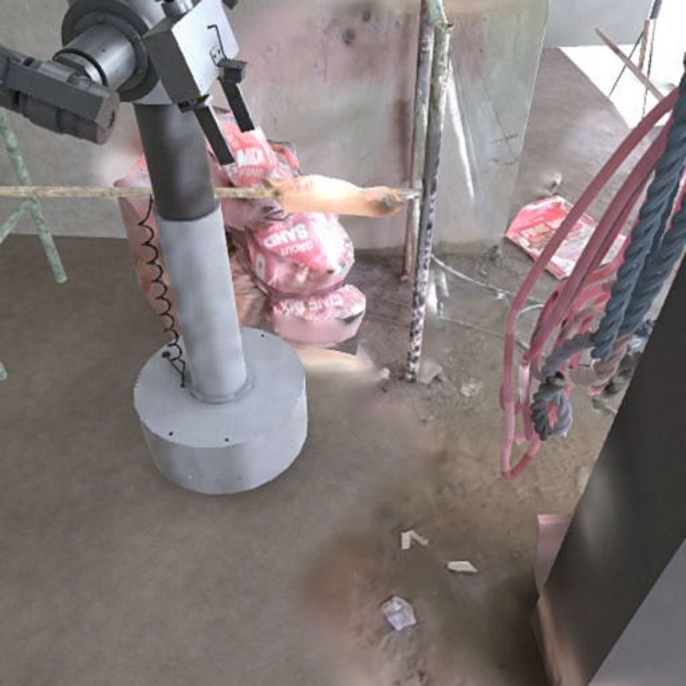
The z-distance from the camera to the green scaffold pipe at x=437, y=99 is 1.61 m.
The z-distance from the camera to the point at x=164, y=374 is 1.96 m.
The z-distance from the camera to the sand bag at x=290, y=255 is 2.24 m.
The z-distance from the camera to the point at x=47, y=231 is 2.60 m.
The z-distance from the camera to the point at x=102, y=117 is 0.94 m.
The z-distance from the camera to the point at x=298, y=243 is 2.26 m.
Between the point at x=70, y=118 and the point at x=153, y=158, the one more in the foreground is the point at x=70, y=118.
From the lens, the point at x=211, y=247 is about 1.55 m away.
